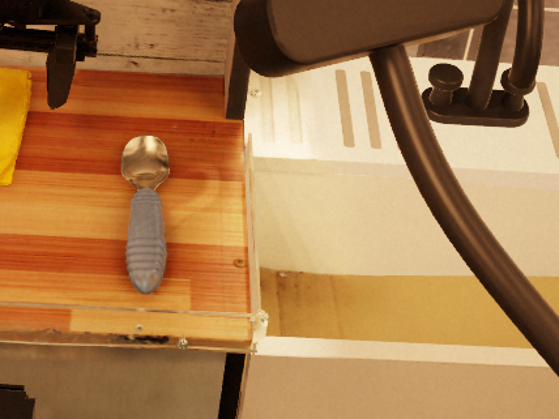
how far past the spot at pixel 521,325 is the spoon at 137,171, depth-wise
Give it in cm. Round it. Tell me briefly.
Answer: 49 cm behind.
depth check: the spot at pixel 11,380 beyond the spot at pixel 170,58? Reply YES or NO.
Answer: NO.
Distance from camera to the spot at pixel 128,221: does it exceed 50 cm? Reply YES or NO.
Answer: YES.
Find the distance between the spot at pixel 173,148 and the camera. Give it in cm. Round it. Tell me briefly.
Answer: 96 cm or so.
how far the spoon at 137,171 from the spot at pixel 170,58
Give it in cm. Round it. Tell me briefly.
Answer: 11 cm or so.
